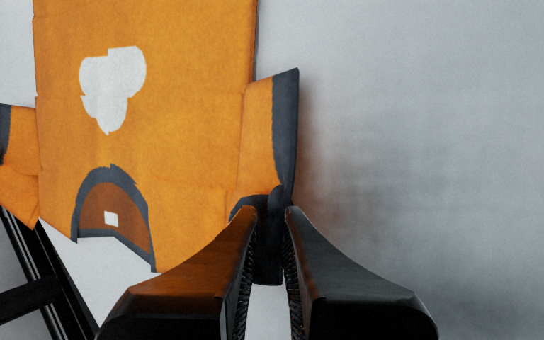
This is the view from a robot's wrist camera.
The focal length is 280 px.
How far off is the spot at (197, 173) from whoever took this picture?
=> 7.5 inches
Calculate the distance from the spot at (438, 188) to the spot at (305, 299).
=> 3.5 inches
Camera distance of the spot at (409, 115)?
=> 4.9 inches
Give me the range from the camera to the spot at (438, 188).
=> 4.8 inches
